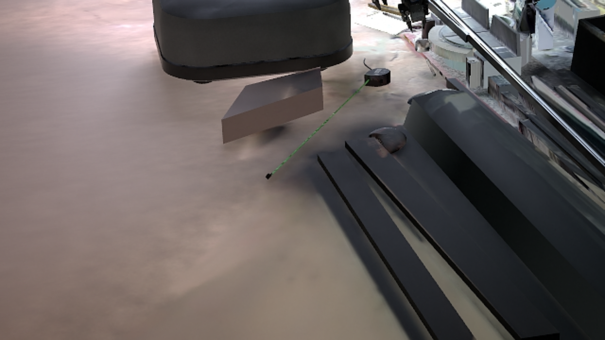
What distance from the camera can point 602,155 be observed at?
3480 mm

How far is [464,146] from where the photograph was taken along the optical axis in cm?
360.0

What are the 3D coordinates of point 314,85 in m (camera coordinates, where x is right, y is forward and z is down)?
(0.035, 4.056, -0.249)

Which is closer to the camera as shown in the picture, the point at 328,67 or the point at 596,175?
the point at 596,175

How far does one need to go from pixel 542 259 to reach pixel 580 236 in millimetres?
101

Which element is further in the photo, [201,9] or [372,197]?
[201,9]

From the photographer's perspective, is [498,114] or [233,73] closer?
[498,114]

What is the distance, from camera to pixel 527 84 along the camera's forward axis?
12.775 ft

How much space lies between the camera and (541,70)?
426.6 cm

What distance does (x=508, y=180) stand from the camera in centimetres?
339.7

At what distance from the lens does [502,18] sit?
14.368ft

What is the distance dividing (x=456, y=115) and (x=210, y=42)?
83.1cm

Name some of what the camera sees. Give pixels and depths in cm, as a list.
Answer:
- black profile (506, 297): 303.2 cm
- flat brownish-grey block (249, 120): 391.6 cm
- black tape measure (371, 77): 421.6 cm

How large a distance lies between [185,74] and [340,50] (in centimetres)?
48.5

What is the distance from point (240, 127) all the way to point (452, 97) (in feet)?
1.981

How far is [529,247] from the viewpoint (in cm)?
319.1

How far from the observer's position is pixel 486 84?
4.147 metres

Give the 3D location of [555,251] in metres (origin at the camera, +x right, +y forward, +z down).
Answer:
(0.566, 3.086, 0.183)
